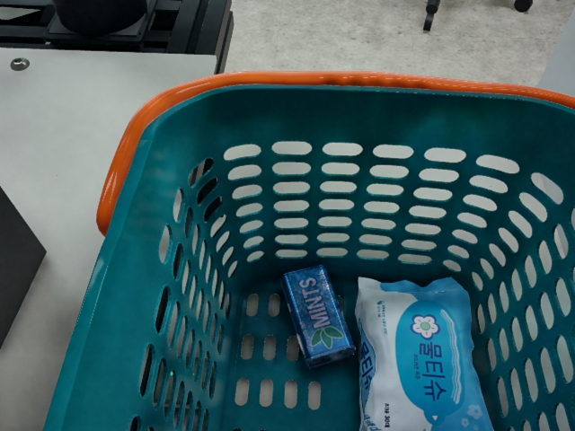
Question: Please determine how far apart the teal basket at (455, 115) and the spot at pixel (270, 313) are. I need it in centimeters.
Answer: 21.8

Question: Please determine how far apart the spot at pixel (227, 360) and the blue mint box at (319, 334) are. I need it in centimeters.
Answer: 7.3

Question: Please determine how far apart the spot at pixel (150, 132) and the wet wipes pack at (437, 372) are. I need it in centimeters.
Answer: 23.6

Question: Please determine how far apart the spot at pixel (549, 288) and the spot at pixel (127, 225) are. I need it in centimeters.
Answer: 24.9

